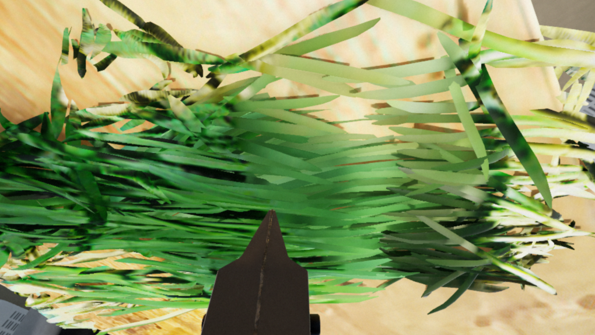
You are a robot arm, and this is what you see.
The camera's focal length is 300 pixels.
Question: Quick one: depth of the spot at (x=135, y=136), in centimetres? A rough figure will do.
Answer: The depth is 17 cm.

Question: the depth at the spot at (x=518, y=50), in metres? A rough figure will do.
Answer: 0.13 m or so.

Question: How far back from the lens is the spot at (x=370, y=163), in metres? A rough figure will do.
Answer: Roughly 0.18 m from the viewpoint.

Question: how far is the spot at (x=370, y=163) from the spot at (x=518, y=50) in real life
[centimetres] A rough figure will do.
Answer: It comes to 9 cm.

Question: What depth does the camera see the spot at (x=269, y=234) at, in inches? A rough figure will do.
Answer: Maybe 4 in.

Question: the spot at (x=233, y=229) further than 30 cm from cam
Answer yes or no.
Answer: no

